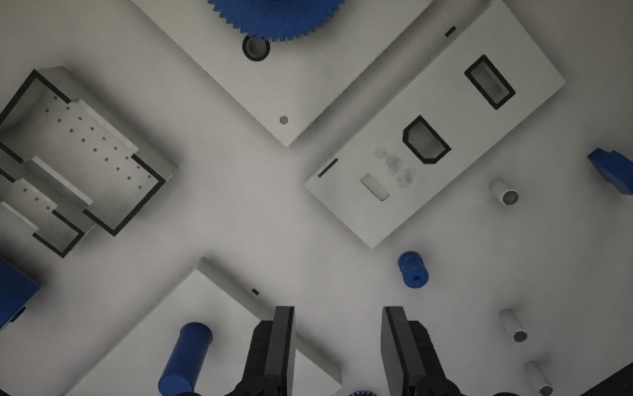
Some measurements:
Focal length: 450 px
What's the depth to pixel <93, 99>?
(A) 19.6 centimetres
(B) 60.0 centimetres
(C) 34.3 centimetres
A

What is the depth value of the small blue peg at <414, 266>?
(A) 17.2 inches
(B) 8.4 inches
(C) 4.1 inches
B

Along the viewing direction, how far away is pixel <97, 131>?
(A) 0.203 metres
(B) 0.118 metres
A

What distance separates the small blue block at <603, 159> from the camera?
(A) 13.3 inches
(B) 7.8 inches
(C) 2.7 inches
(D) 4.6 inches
B

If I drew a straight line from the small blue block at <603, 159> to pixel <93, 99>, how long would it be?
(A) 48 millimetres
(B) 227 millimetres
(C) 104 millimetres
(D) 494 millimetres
B

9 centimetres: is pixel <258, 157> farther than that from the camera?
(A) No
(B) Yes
B

